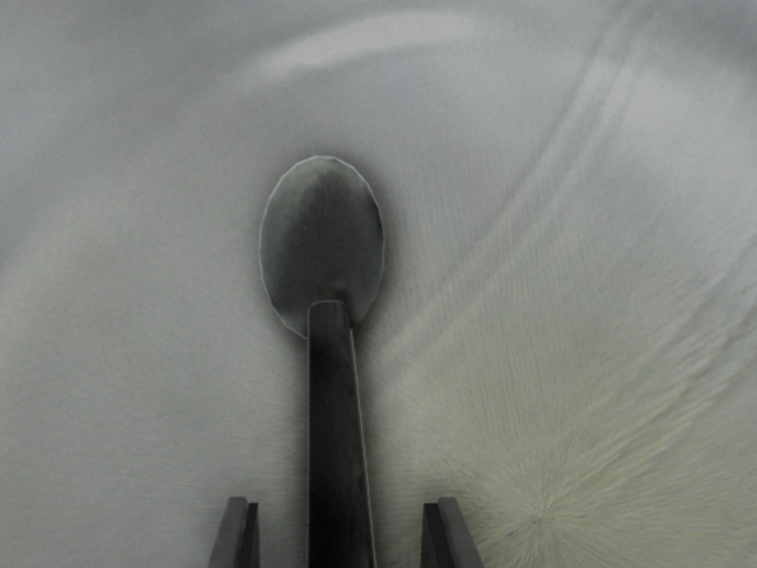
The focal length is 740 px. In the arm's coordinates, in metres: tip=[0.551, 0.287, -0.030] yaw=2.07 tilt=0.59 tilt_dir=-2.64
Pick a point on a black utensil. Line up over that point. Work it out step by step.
Black utensil: at (340, 213)
Going straight down, the gripper lands at: (341, 556)
Gap right in the image ≈ 0.000 m
Gap up in the image ≈ 0.084 m
Image right, in the arm's axes = (cos(yaw), sin(yaw)) = (cos(2.07), sin(2.07)) = (-0.479, 0.878)
Image up, in the arm's axes = (-sin(yaw), cos(yaw)) = (-0.878, -0.479)
Move = gap right × image right + gap up × image up = 0.000 × (-0.479, 0.878) + 0.084 × (-0.878, -0.479) = (-0.074, -0.040) m
Goal = tip + move = (0.551, 0.287) + (-0.074, -0.040) = (0.477, 0.247) m
Distance to move = √((-0.074)² + (-0.040)²) = 0.084 m
Already lined up (within 0.02 m)? 0.084 ≥ 0.02, so no
